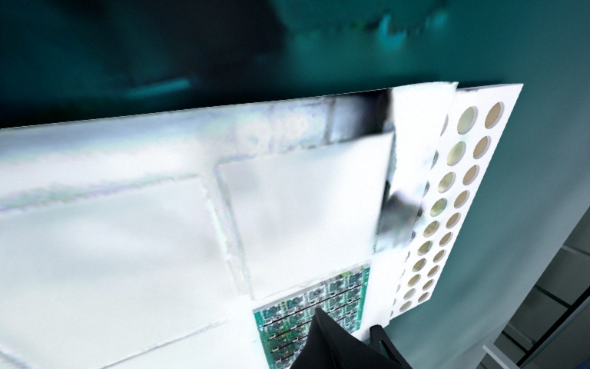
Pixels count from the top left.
Q1. To grab the point at (556, 144), do I steer left or right?
A1. right

Q2. Is the white board seen at (456, 151) further left than the gripper is? Answer yes or no.
A2. no

Q3. How far do I shift left or right to line up with the point at (129, 232)? Write numbers in words.
A3. four inches to the left

